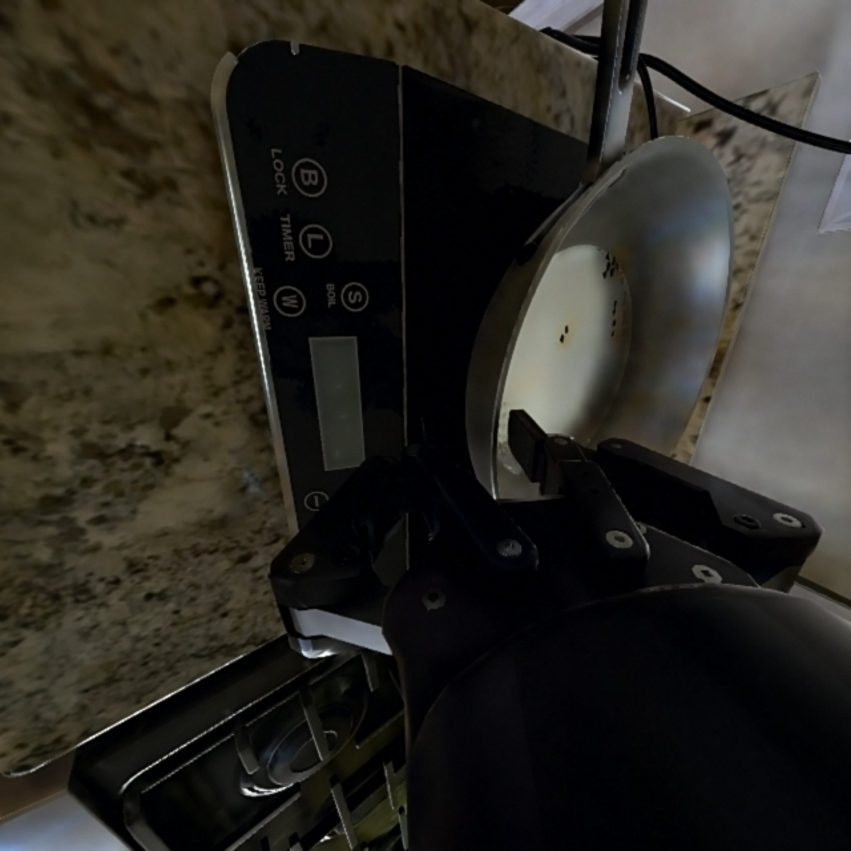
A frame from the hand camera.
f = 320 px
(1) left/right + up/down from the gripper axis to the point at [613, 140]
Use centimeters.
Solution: Right: 5.7 cm, then up: 12.7 cm
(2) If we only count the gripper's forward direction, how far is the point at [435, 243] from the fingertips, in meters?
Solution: Approximately 0.033 m
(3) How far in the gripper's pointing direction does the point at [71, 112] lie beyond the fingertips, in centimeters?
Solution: Approximately 2.3 cm
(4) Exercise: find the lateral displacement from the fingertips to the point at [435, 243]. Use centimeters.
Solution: Left: 1.8 cm
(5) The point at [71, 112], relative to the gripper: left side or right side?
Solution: Left
